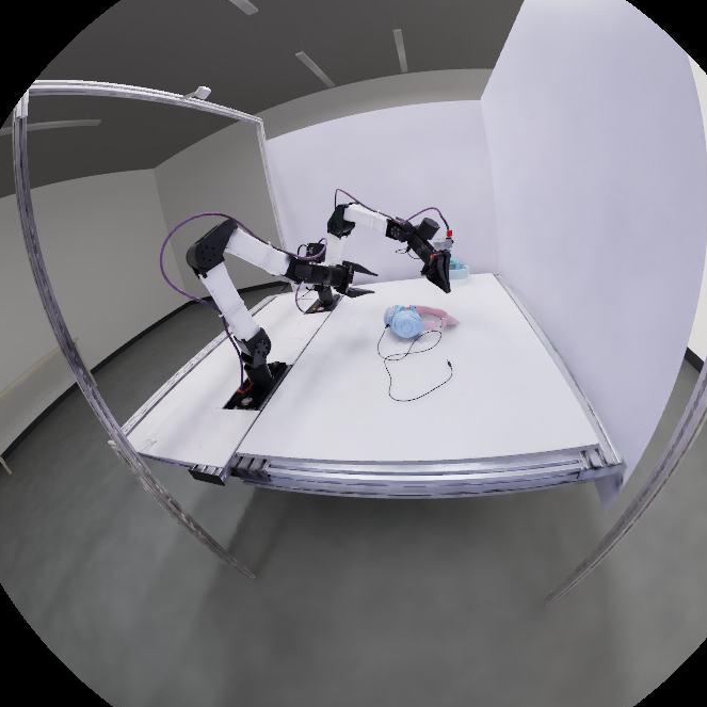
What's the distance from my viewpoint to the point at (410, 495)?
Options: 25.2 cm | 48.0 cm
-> 48.0 cm
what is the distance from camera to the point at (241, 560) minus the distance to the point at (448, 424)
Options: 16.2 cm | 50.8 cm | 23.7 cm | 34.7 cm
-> 50.8 cm
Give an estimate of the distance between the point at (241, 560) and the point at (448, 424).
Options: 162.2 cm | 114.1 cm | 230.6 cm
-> 114.1 cm
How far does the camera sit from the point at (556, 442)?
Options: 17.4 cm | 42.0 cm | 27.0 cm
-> 42.0 cm
